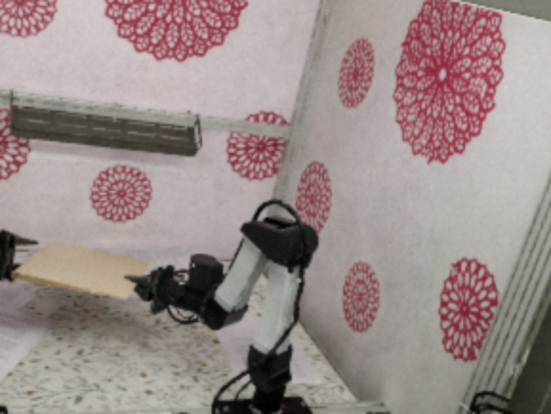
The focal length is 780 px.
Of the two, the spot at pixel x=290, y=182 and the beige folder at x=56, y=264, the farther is the spot at pixel x=290, y=182.
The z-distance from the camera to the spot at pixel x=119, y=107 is 6.7 feet.
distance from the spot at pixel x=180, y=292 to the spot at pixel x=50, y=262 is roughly 1.0 feet
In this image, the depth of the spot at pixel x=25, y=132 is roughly 6.3 feet.
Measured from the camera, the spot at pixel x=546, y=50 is 4.6 feet away.
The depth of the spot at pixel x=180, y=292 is 5.5 feet.
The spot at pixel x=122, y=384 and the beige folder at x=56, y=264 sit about 1.0 feet from each other.
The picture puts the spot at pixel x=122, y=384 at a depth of 5.3 feet.
